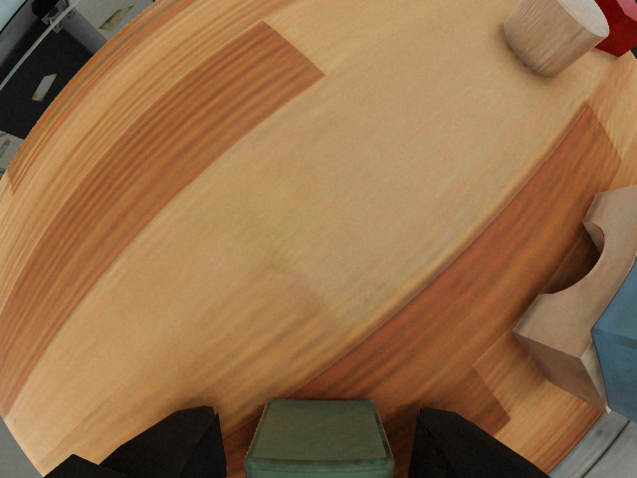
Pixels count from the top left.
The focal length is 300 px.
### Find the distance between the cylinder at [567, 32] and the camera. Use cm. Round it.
approx. 5 cm

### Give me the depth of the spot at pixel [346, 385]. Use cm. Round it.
approx. 7 cm

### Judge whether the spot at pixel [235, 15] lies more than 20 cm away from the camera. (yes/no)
no

